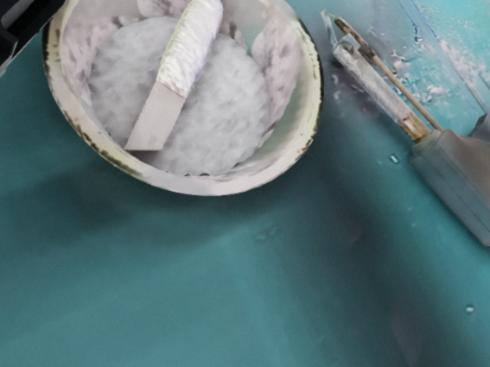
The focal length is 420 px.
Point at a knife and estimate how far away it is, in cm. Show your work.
Pixel: (189, 41)
Endpoints: (159, 68), (196, 83)
Span in pixels = sqrt((196 - 159)^2 + (83 - 68)^2) = 40 px
Real span ≈ 2.0 cm
Depth = focal length * real span / span in pixels = 420 * 2.0 / 40 = 21.0 cm
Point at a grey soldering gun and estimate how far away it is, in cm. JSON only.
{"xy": [488, 203], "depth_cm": 25.4}
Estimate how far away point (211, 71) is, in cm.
23.9
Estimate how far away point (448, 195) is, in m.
0.270
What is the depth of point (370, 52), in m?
0.282
